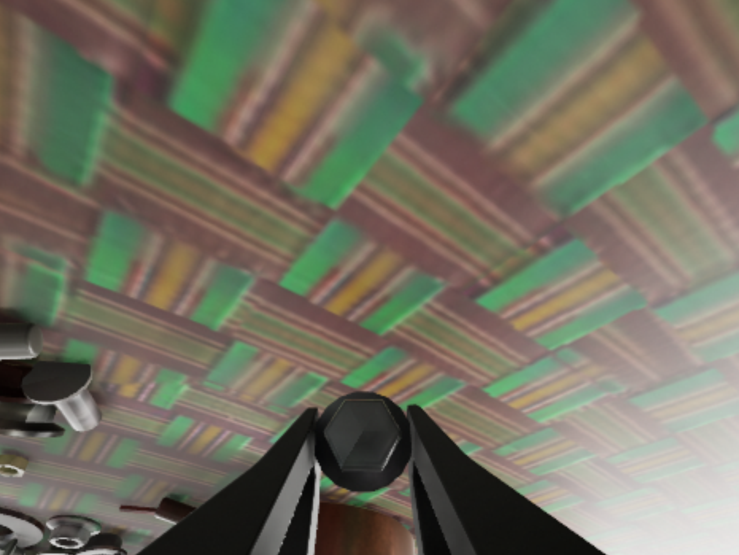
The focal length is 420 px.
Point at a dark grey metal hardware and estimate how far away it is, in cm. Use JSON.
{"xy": [350, 444], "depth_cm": 9.5}
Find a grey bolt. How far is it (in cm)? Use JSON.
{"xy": [80, 414], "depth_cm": 14.5}
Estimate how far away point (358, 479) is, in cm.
9.8
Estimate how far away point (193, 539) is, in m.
0.056
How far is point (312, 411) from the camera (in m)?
0.107
